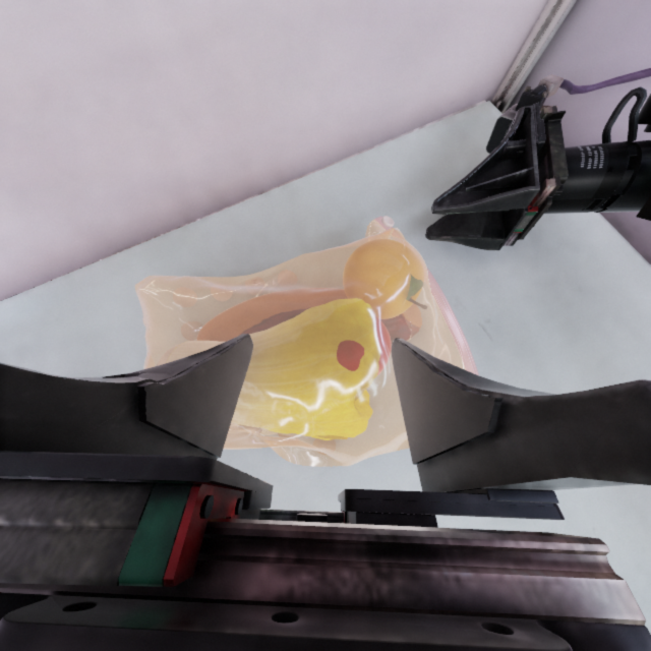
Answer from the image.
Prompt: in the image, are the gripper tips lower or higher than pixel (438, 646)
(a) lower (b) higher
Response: (b) higher

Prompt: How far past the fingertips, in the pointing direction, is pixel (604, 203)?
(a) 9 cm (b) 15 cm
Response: (b) 15 cm

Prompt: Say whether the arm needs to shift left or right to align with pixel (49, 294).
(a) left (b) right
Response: (a) left

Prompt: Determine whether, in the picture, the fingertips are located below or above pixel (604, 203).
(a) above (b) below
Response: (b) below

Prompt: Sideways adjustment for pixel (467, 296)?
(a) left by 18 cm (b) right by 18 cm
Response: (b) right by 18 cm

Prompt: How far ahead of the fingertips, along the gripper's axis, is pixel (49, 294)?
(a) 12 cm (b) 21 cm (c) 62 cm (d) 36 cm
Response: (a) 12 cm

